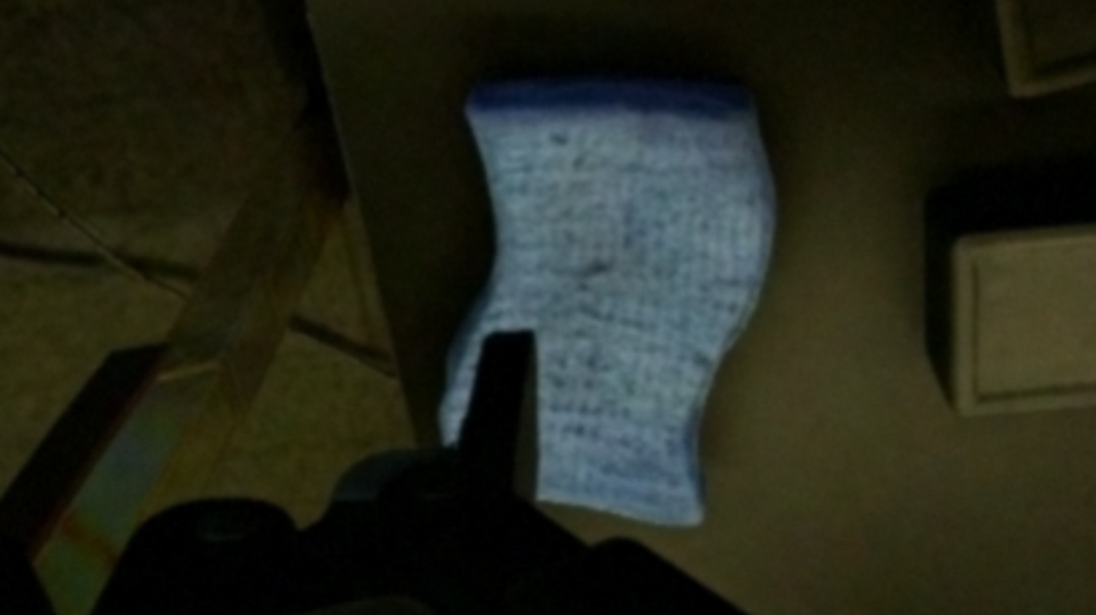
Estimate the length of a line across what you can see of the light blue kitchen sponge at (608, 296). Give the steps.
Physical size ≈ 6.3 cm
Endpoints: (486, 285), (753, 309)
Size in the image = √((753 - 486)² + (309 - 285)²) = 268 px
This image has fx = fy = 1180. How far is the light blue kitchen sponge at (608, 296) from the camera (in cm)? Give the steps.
Depth = focal length × physical size / size in the image = 1180 × 6.3 / 268 = 27.7 cm
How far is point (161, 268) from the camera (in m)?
1.141
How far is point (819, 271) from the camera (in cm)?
29.9
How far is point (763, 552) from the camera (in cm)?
34.1
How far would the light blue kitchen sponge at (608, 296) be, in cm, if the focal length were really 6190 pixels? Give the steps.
Depth = focal length × physical size / size in the image = 6190 × 6.3 / 268 = 145.5 cm
